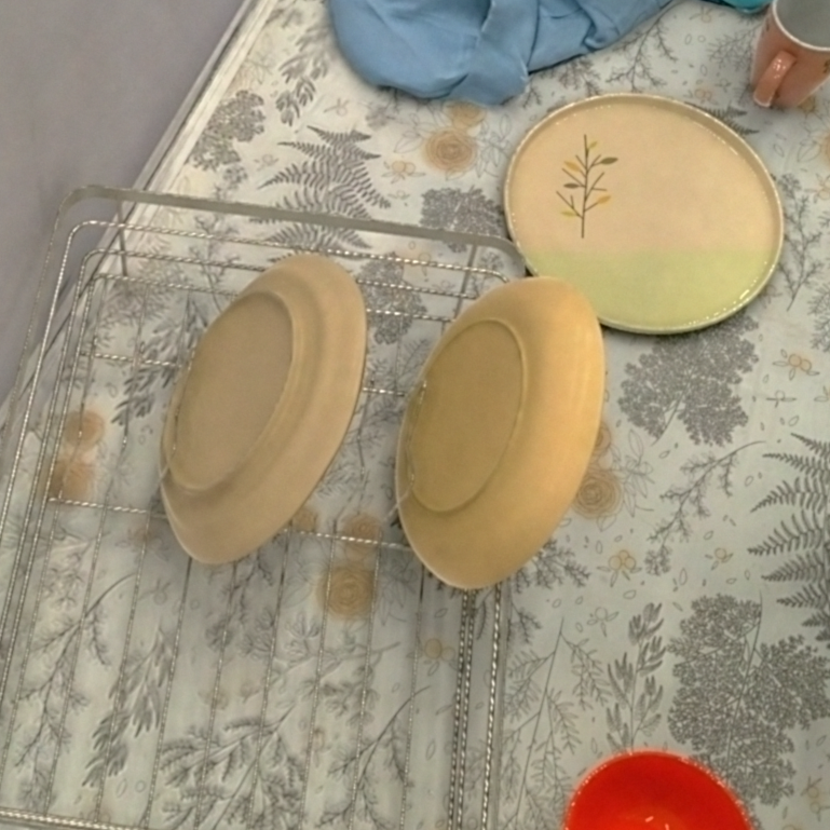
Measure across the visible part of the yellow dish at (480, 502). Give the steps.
Actual size ≈ 18.8 cm
Edges: (483, 587), (525, 278)
Apparent size = √((525 − 483)² + (587 − 278)²) = 312 px
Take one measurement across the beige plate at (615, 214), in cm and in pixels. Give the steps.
Actual size ≈ 20.9 cm
Edges: (531, 130), (759, 292)
Apparent size = √((759 − 531)² + (292 − 130)²) = 280 px
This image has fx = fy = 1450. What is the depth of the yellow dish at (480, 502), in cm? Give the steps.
Distance = focal length × actual size ÷ apparent size = 1450 × 18.8 ÷ 312 = 87.4 cm
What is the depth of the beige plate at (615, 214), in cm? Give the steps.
Distance = focal length × actual size ÷ apparent size = 1450 × 20.9 ÷ 280 = 108.2 cm
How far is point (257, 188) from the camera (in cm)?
109.6
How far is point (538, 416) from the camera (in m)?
0.82
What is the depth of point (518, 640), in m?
0.94
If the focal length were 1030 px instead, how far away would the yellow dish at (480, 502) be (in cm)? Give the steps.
Distance = focal length × actual size ÷ apparent size = 1030 × 18.8 ÷ 312 = 62.1 cm
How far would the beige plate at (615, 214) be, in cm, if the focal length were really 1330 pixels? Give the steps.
Distance = focal length × actual size ÷ apparent size = 1330 × 20.9 ÷ 280 = 99.3 cm
